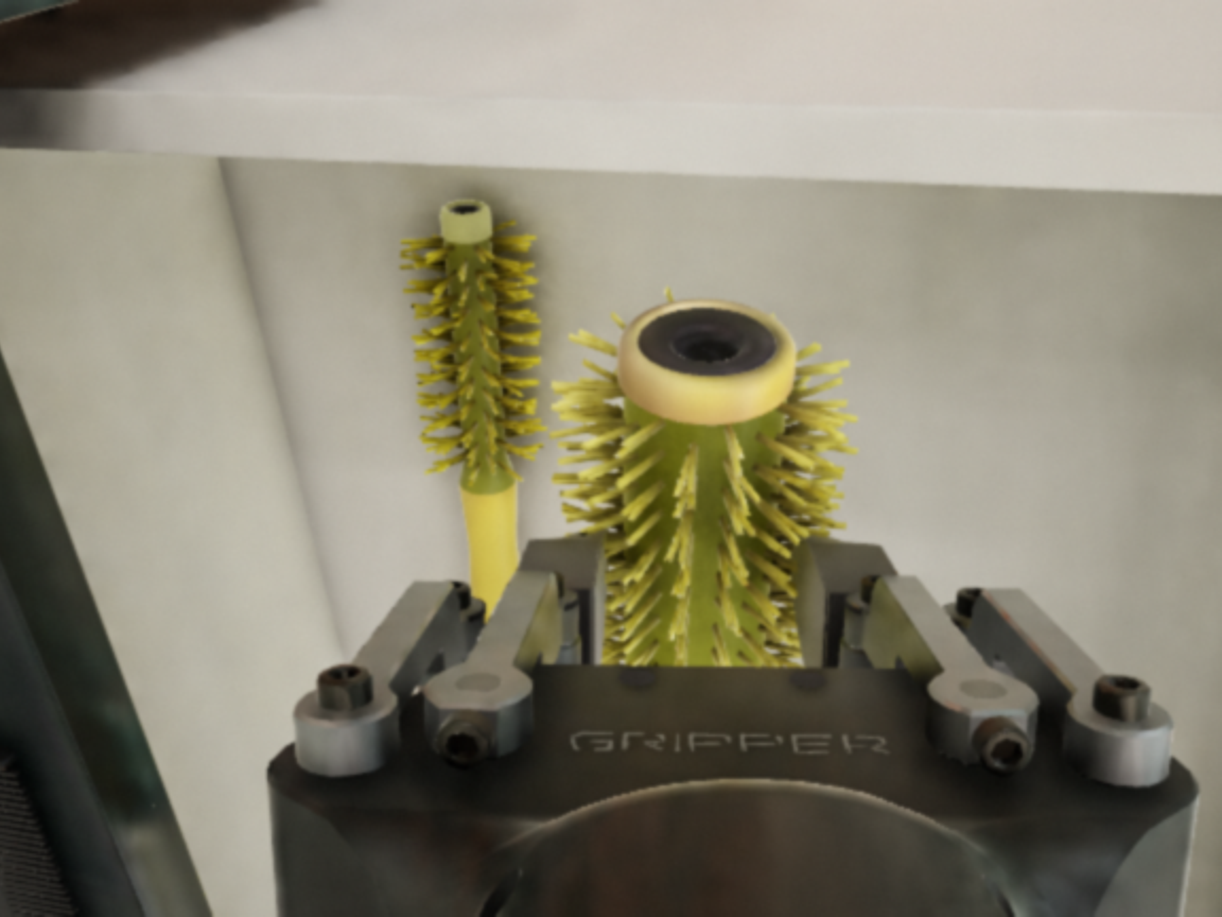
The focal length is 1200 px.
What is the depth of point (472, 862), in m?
0.104
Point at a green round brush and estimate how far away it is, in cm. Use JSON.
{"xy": [718, 414], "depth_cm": 19.1}
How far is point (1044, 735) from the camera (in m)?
0.128
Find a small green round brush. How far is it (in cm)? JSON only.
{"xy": [463, 245], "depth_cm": 32.3}
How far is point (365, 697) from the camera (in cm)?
11.8
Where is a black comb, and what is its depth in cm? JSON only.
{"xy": [15, 873], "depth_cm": 24.4}
